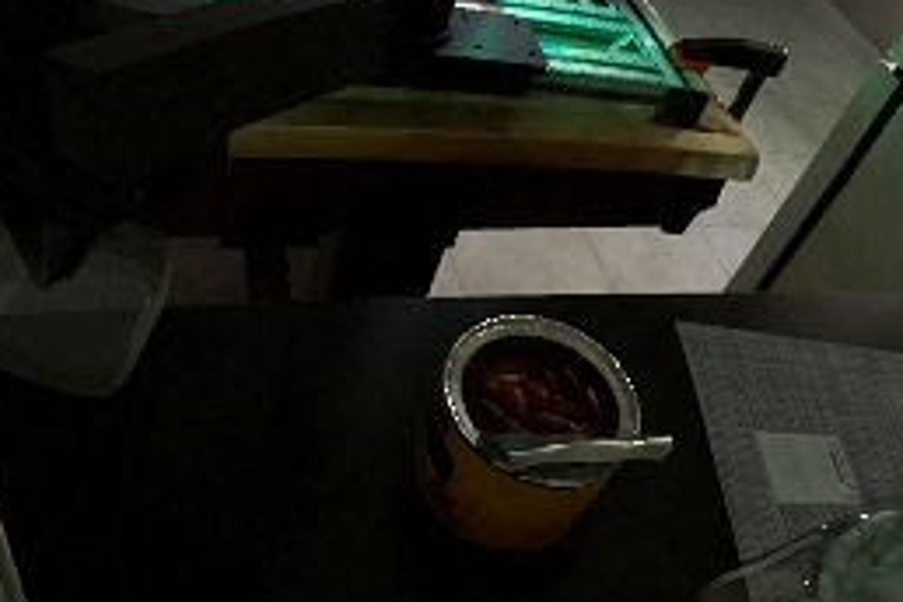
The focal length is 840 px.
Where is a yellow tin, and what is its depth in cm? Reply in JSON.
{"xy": [491, 502], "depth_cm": 33.7}
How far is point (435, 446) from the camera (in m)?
0.35
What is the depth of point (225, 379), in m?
0.38
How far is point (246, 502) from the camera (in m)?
0.35
